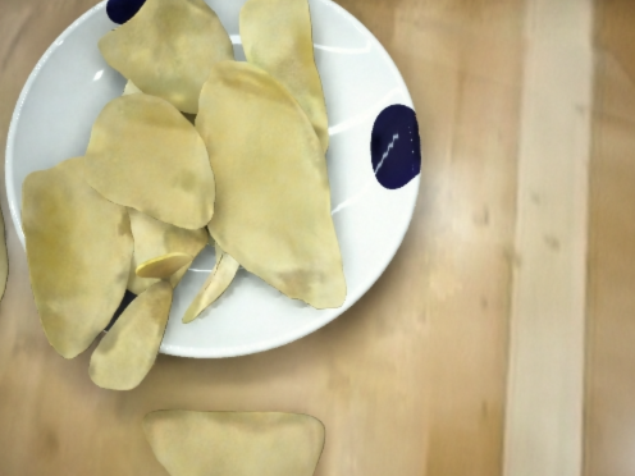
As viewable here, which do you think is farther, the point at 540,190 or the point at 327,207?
the point at 540,190

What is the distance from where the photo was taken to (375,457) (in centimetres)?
23.9

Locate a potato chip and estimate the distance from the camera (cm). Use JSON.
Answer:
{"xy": [129, 353], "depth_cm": 21.6}

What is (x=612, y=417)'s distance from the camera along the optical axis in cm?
24.5

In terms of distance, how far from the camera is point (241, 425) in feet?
0.779

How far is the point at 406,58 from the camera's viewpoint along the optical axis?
27.7 cm

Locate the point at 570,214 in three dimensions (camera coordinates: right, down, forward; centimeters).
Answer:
(9.3, -0.9, 26.4)

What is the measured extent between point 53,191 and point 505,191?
0.521 feet

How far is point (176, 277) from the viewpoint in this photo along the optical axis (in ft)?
0.779

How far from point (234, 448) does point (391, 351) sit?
0.202 feet

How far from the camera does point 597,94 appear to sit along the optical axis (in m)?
0.277

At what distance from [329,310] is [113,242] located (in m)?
0.074

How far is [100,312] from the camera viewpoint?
223mm

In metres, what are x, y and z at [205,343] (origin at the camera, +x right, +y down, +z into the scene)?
(-0.035, 0.033, 0.224)

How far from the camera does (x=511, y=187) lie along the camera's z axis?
265mm

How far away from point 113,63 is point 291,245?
89mm

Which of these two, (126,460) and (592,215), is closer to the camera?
(126,460)
